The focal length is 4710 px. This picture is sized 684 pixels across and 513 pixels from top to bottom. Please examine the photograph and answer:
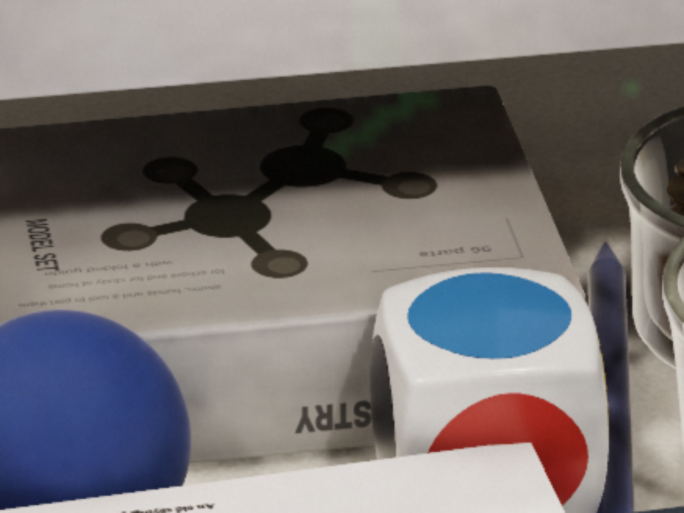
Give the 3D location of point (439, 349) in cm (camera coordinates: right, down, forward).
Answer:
(2.3, 2.2, 112.6)

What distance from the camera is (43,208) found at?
121.2 cm

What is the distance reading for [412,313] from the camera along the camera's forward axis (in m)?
1.139

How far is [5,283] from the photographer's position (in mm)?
1179

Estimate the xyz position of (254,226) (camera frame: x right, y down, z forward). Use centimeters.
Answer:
(-2.2, -0.8, 120.4)

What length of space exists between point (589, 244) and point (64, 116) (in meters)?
0.162

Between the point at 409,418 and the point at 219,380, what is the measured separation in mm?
66

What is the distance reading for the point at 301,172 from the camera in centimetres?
122.7

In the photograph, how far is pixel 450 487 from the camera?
110.9 centimetres

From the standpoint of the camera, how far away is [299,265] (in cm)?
118.7

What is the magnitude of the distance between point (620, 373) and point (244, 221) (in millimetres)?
103

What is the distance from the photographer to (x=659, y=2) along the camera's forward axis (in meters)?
1.167

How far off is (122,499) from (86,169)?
150 mm

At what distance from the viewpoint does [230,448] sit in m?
1.179

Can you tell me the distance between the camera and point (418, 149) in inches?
48.73

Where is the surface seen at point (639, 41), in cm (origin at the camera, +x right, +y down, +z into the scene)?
(7.4, -5.3, 117.2)

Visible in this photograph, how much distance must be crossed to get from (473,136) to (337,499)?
16.9cm
